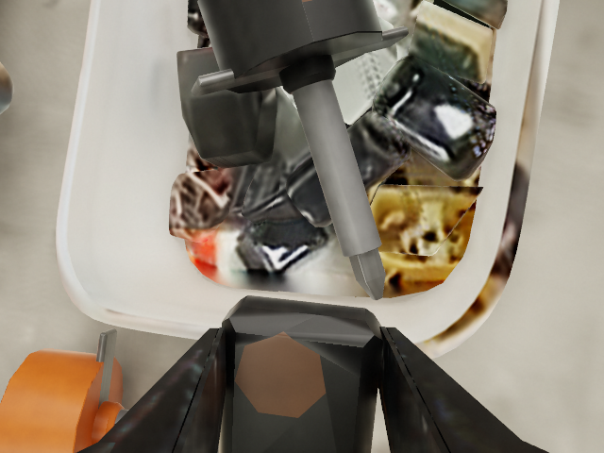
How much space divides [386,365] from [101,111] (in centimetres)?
13.1

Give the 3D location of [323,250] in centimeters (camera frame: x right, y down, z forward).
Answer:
(0.7, 0.8, 18.2)

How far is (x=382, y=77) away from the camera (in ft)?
0.56

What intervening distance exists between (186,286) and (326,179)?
2.51 inches

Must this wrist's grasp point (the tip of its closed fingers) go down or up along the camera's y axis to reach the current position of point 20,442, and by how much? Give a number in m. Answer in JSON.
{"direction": "down", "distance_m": 0.051}

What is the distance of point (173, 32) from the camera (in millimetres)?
190

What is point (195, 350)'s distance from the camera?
0.06m

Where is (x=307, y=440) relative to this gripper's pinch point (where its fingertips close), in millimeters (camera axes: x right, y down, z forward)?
(1, 12, -4)

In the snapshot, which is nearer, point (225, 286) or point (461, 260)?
point (461, 260)

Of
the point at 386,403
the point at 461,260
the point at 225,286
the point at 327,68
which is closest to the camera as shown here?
the point at 386,403

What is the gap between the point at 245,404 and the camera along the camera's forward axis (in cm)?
6.9

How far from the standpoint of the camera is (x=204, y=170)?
197 millimetres

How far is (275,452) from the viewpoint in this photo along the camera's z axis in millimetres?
71

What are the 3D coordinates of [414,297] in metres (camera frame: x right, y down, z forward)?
(0.037, 0.024, 0.178)

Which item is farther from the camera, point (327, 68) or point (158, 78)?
point (158, 78)

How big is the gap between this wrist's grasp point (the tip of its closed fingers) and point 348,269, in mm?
107

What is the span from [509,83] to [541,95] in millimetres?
29

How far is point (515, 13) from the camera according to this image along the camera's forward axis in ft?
0.47

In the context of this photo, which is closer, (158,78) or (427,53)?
(427,53)

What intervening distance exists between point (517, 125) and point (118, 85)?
11.8cm

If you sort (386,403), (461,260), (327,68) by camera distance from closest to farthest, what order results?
(386,403) → (327,68) → (461,260)

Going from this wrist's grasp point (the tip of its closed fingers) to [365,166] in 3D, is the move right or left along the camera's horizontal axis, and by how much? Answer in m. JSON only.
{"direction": "right", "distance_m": 0.020}

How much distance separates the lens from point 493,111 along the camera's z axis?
0.505 ft

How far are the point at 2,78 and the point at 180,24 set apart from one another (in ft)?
0.23

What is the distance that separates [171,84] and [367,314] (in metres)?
0.15

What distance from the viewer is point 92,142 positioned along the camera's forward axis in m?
0.16

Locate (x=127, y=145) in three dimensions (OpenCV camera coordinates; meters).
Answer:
(-0.057, -0.026, 0.172)
